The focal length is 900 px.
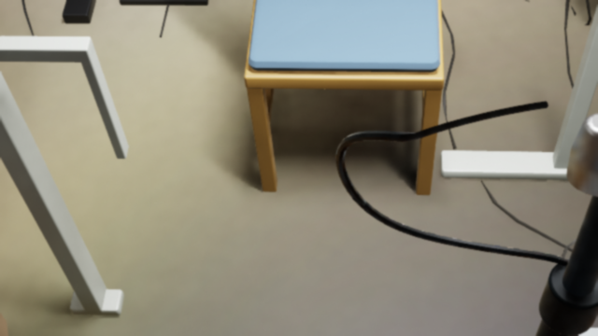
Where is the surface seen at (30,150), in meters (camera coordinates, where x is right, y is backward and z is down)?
(-0.490, -1.652, -0.032)

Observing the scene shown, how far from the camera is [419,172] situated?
2203 mm

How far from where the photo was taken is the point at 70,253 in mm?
1891

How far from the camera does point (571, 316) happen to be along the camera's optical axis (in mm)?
512

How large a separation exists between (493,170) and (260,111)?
0.637 metres

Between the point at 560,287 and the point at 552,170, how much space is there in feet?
5.985

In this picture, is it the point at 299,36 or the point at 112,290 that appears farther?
the point at 112,290

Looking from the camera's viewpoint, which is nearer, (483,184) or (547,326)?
(547,326)

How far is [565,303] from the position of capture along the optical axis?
0.506 m

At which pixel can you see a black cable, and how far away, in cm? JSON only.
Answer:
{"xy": [353, 138], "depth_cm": 40.3}

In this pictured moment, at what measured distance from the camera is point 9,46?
1.390 m

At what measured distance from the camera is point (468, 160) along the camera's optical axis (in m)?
2.300

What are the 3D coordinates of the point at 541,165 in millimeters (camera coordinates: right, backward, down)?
(610, -2278, -6)

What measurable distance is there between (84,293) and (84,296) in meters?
0.014

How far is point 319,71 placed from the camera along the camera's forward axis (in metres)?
1.949

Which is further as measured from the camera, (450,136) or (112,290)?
(450,136)

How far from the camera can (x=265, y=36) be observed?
1.962m

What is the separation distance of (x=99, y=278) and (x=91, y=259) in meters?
0.082
